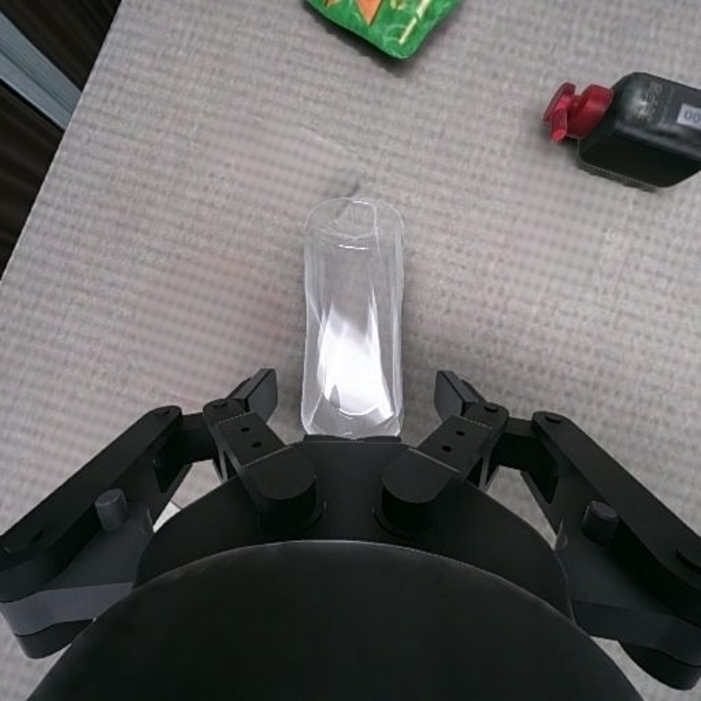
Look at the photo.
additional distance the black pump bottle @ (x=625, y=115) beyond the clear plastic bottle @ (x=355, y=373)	2.8 centimetres
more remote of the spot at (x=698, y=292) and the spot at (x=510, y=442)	the spot at (x=698, y=292)
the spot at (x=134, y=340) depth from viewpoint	21.0 centimetres
